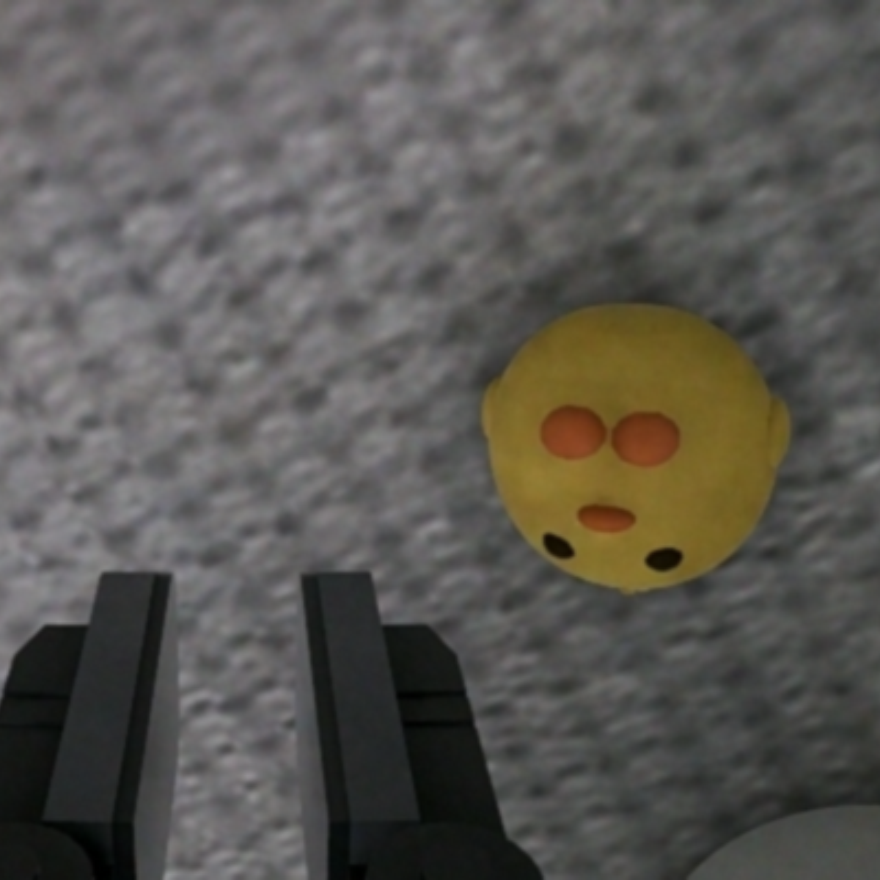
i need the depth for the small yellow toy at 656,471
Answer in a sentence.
In this image, the depth of the small yellow toy at 656,471 is roughly 16.1 centimeters.

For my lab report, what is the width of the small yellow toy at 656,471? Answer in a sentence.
Measured across, the small yellow toy at 656,471 comes to 3.4 centimeters.

